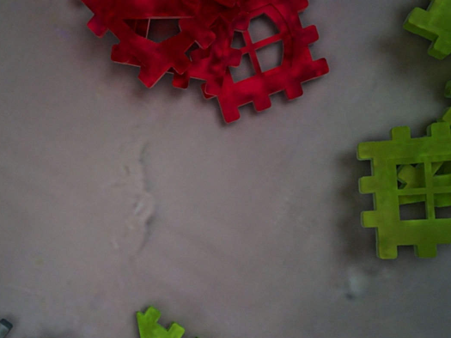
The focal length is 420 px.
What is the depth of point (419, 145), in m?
0.169
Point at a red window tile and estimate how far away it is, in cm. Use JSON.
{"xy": [262, 84], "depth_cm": 18.2}
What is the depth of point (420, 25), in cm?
16.1
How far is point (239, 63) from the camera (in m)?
0.175
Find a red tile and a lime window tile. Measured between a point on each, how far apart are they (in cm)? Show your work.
Red tile: at (173, 50), depth ≈ 16.9 cm
Lime window tile: at (408, 152), depth ≈ 17.0 cm
Difference in the image plane ≈ 10.4 cm
Depth difference = 17.0 - 16.9 = 0.1 cm
Distance = √(difference in the image plane² + depth difference²) = √(10.4² + 0.1²) = 10.4 cm
